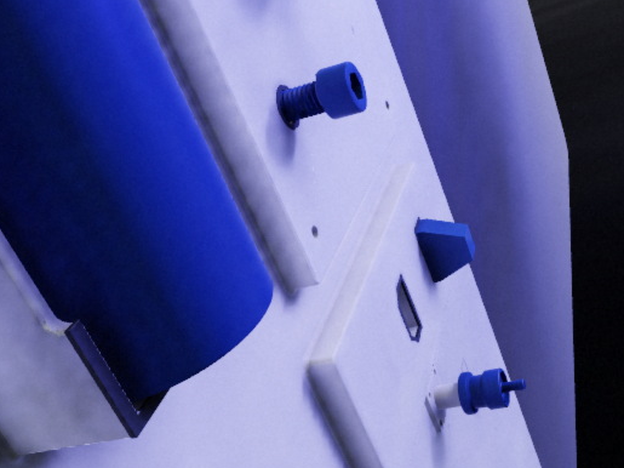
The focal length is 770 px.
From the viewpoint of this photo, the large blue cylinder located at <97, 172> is 9.4 cm away.
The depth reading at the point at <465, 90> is 46.4 cm.
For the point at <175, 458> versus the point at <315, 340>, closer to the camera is the point at <175, 458>.
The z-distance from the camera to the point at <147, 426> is 13.7 cm.
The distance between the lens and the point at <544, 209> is 67.0 cm.
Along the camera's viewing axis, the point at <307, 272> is 18.7 cm out.
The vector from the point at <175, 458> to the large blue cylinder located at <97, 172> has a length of 6.7 cm.
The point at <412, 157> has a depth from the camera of 31.0 cm.
